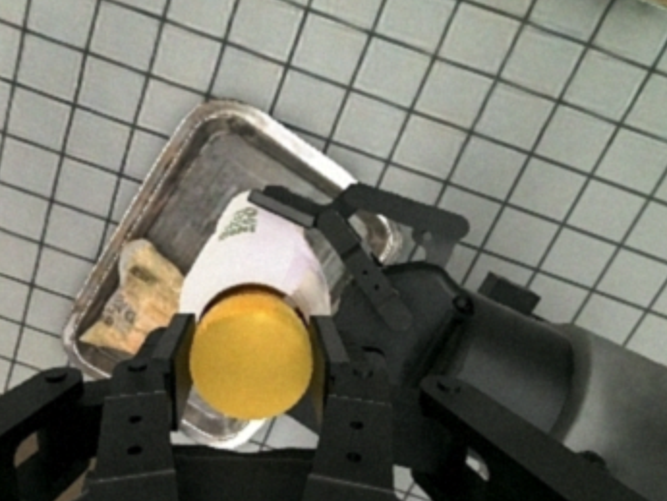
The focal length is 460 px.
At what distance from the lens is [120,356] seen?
14.23 inches

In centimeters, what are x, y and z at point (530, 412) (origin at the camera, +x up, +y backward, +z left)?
(-6.9, -21.4, -7.9)

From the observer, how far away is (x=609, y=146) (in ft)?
1.26

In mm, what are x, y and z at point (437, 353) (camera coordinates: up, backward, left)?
(-50, -236, -47)

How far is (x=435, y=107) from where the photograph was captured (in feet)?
1.17

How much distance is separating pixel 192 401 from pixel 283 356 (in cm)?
28.4

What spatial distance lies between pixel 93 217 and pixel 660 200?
42.8 centimetres

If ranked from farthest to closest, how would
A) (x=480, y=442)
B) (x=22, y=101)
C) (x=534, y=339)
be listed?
(x=22, y=101), (x=534, y=339), (x=480, y=442)

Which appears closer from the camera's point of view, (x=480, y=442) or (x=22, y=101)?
(x=480, y=442)

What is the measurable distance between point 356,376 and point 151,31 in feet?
1.00

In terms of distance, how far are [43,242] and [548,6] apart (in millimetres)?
405

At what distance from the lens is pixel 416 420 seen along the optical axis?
0.11 m

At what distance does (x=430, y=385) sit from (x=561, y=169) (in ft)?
1.04

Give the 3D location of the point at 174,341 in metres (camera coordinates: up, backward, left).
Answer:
(-0.026, -0.123, 0.046)

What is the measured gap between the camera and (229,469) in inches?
2.99

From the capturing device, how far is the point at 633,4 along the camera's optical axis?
0.36m

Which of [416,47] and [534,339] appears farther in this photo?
[416,47]

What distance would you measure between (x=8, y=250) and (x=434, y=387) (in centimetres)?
36.4

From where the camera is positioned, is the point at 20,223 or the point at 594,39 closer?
the point at 20,223

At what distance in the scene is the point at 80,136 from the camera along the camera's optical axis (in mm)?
319

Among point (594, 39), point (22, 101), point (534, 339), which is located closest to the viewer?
point (534, 339)

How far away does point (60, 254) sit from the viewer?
0.34m

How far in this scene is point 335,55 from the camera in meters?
0.34
